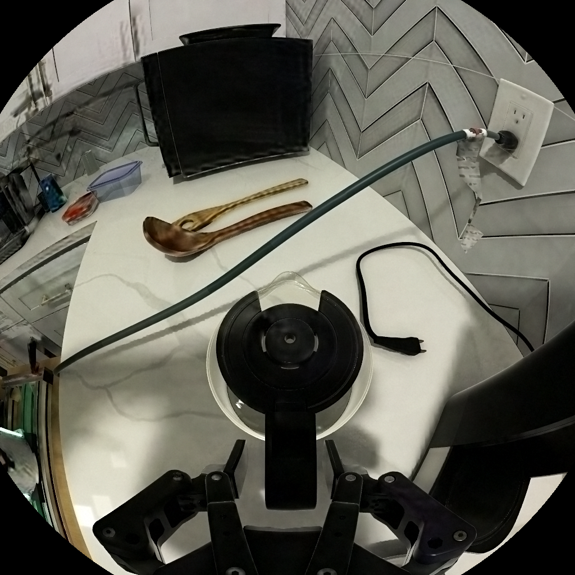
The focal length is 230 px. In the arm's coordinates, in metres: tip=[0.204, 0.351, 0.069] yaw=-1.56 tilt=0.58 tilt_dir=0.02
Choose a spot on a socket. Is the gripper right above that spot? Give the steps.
Socket: at (505, 159)
Going straight down, the gripper lands at: (285, 447)
Error right in the picture ≈ 0.275 m
Error up in the picture ≈ 0.235 m
Picture right, in the arm's axes = (cos(yaw), sin(yaw)) = (cos(-1.56), sin(-1.56)) = (0.011, -1.000)
Picture up, in the arm's axes = (-sin(yaw), cos(yaw)) = (1.000, 0.011)
Move = error right × picture right + error up × picture up = 0.275 × (0.011, -1.000) + 0.235 × (1.000, 0.011) = (0.238, -0.272) m
Target = tip + move = (0.204, 0.351) + (0.238, -0.272) = (0.442, 0.079) m
Length of the move = √(0.238² + (-0.272)²) = 0.361 m
Lined up (within 0.02 m)? 0.361 ≥ 0.02, so no
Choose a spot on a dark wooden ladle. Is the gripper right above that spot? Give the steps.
Dark wooden ladle: at (180, 242)
Going straight down, the gripper lands at: (285, 447)
Error right in the picture ≈ -0.164 m
Error up in the picture ≈ 0.263 m
Picture right, in the arm's axes = (cos(yaw), sin(yaw)) = (cos(-1.56), sin(-1.56)) = (0.011, -1.000)
Picture up, in the arm's axes = (-sin(yaw), cos(yaw)) = (1.000, 0.011)
Move = error right × picture right + error up × picture up = -0.164 × (0.011, -1.000) + 0.263 × (1.000, 0.011) = (0.261, 0.167) m
Target = tip + move = (0.204, 0.351) + (0.261, 0.167) = (0.465, 0.518) m
Length of the move = √(0.261² + 0.167²) = 0.310 m
Lined up (within 0.02 m)? 0.310 ≥ 0.02, so no
